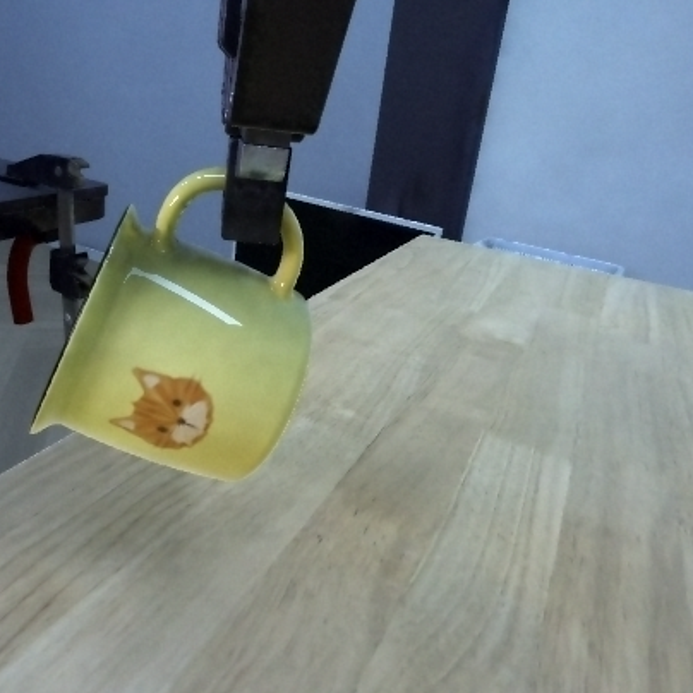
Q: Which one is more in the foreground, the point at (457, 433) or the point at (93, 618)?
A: the point at (93, 618)
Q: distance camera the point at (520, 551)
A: approximately 0.293 metres
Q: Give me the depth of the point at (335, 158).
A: approximately 1.880 metres
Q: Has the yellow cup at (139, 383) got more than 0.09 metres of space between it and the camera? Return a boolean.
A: true
